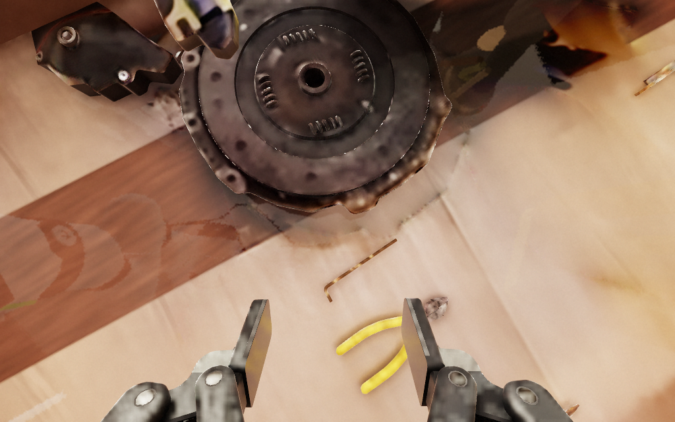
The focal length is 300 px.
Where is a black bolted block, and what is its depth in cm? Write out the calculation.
Pixel: (115, 51)
Endpoints: (79, 91), (126, 22)
Size in pixels = sqrt((126 - 79)^2 + (91 - 22)^2) = 83 px
Physical size ≈ 8.4 cm
Distance from the camera = focal length * physical size / size in pixels = 300 * 8.4 / 83 = 30.4 cm
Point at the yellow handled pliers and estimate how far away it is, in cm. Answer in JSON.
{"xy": [394, 324], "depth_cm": 29.2}
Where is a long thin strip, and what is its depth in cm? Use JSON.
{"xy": [663, 73], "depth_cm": 33.2}
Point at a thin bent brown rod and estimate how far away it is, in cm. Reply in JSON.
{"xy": [372, 256], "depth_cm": 30.5}
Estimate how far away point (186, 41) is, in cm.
14.9
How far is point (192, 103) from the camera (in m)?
0.280
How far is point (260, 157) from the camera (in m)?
0.273
